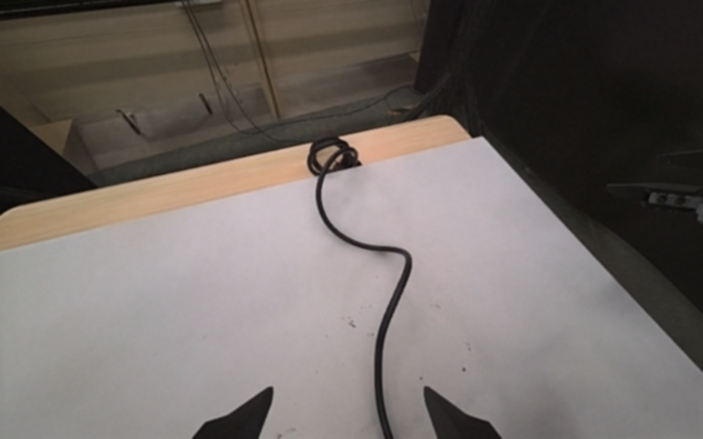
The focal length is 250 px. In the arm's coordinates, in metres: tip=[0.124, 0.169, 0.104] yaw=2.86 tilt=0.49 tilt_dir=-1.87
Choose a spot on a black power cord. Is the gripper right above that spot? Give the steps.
Black power cord: at (385, 324)
Spot straight below the gripper: (348, 379)
Offset right in the picture ≈ 0.033 m
Offset up in the picture ≈ 0.042 m
Picture right, in the arm's axes = (cos(yaw), sin(yaw)) = (cos(2.86), sin(2.86)) = (-0.961, 0.278)
Picture up, in the arm's axes = (-sin(yaw), cos(yaw)) = (-0.278, -0.961)
Move = offset right × picture right + offset up × picture up = 0.033 × (-0.961, 0.278) + 0.042 × (-0.278, -0.961) = (-0.043, -0.031) m
New position = tip + move = (0.124, 0.169) + (-0.043, -0.031) = (0.081, 0.138) m
Length of the move = √((-0.043)² + (-0.031)²) = 0.053 m
Lined up (within 0.02 m)? 0.053 ≥ 0.02, so no
